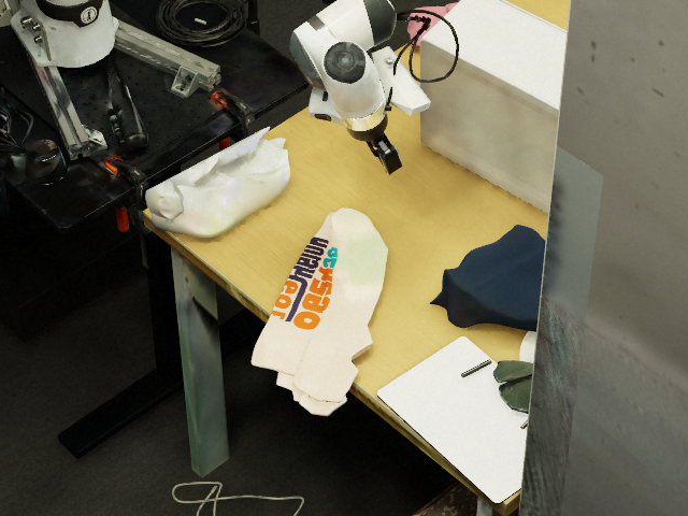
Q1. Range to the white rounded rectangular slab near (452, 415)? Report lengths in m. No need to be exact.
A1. 3.3

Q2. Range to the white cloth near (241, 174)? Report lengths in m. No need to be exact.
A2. 3.6

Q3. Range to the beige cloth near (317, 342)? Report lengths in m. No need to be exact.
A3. 3.4

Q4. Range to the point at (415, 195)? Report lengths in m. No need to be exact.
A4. 3.6

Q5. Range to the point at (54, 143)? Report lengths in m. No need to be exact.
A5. 3.6

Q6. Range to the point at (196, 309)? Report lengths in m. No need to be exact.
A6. 3.7

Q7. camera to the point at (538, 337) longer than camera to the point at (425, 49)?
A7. nope

